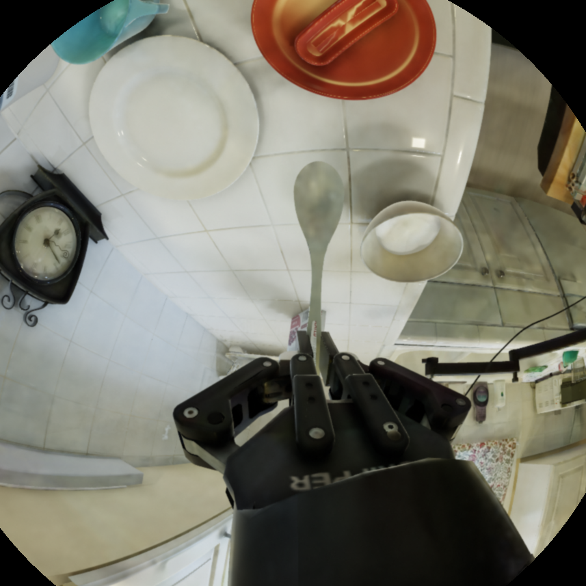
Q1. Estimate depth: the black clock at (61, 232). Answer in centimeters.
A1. Roughly 26.2 centimeters

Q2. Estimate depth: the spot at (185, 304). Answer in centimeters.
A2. Roughly 64.3 centimeters

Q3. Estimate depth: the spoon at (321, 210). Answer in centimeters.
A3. Roughly 15.6 centimeters

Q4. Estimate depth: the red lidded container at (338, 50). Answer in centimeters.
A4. Roughly 9.4 centimeters

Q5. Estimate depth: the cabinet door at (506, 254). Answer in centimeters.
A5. Roughly 71.8 centimeters

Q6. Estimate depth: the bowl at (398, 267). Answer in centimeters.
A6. Roughly 31.4 centimeters

